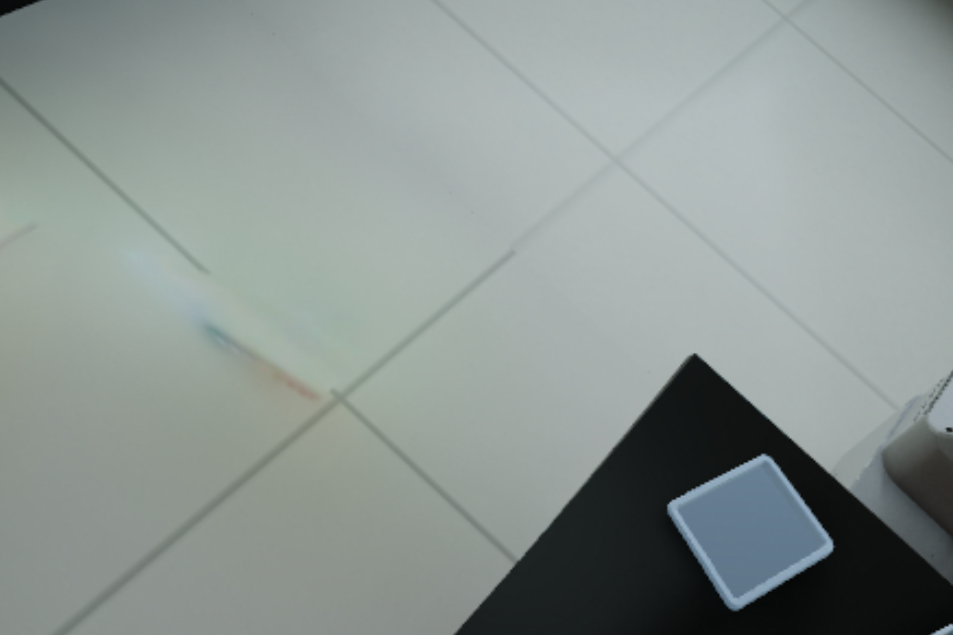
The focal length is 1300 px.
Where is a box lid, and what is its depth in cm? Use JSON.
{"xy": [751, 540], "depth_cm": 138.2}
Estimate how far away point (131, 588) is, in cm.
152.2
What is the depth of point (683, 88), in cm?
260.1
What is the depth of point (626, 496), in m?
1.345
